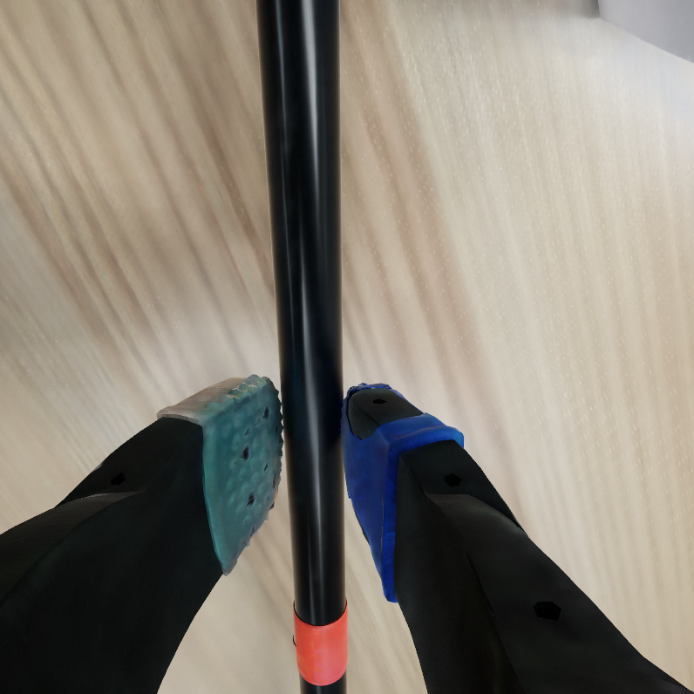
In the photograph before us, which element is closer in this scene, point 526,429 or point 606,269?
point 606,269

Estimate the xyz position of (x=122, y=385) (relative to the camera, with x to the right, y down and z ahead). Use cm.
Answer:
(-5.2, 0.9, 15.4)

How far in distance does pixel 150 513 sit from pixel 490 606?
0.151 ft

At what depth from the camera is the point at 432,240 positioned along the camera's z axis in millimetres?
138

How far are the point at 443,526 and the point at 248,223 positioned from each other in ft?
0.27

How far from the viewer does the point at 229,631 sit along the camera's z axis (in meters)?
0.20

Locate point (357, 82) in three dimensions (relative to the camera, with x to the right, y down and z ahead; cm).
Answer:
(0.2, -5.0, 12.1)

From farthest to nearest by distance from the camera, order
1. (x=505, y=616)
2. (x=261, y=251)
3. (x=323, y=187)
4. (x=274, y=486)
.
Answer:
(x=261, y=251) → (x=274, y=486) → (x=323, y=187) → (x=505, y=616)

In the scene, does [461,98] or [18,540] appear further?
[461,98]

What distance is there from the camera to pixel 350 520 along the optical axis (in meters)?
0.18

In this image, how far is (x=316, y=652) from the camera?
0.15 metres

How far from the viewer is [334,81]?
0.09m

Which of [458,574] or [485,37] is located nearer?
[458,574]

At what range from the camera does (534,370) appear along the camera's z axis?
0.510 feet

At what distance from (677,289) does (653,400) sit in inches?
1.22

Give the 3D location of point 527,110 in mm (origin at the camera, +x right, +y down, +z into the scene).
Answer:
(36, -47, 124)

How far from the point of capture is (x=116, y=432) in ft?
0.53

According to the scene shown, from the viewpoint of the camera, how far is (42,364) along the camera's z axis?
0.15 meters

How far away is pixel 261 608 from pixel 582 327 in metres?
0.12

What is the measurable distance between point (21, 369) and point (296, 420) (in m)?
0.07

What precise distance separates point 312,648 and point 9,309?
0.327 feet

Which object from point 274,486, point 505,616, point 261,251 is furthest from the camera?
point 261,251

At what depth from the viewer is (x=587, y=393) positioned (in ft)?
0.52
